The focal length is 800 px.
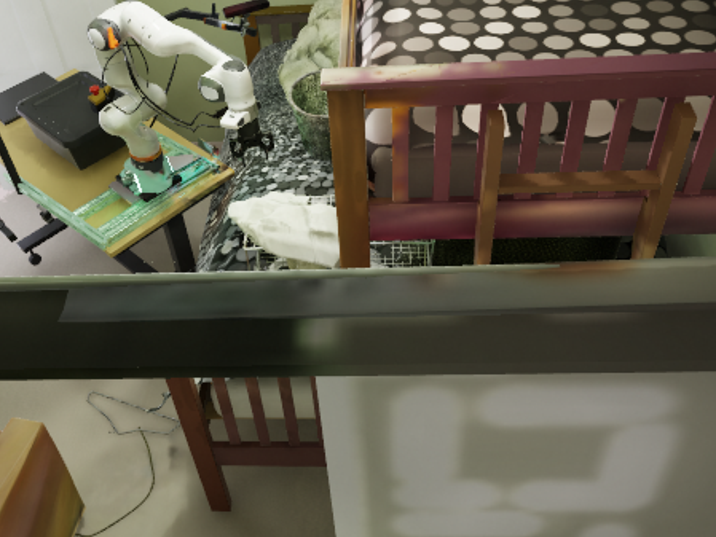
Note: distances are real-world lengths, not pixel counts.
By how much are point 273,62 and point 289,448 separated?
1883 millimetres

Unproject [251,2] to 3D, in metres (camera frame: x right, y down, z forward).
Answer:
(-0.390, -0.972, 2.898)

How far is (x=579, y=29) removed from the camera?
2.05 meters

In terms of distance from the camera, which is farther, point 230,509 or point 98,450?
point 98,450

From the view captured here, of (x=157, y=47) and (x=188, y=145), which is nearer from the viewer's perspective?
(x=157, y=47)

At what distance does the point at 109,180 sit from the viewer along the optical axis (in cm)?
312.4

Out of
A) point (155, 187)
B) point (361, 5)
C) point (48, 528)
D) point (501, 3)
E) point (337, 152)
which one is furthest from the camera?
point (155, 187)

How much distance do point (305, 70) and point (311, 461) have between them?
1698mm

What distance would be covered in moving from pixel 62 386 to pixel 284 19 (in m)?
1.96

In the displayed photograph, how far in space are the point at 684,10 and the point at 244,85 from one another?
1212 millimetres

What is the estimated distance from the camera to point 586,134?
180.9 cm

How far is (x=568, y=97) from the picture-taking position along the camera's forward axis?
165.8 centimetres

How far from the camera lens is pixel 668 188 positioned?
1720mm

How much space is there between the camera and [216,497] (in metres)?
2.88

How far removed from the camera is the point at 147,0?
3.84 m

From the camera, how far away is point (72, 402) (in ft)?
10.91

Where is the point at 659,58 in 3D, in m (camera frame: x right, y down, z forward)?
(0.595, -0.417, 1.624)
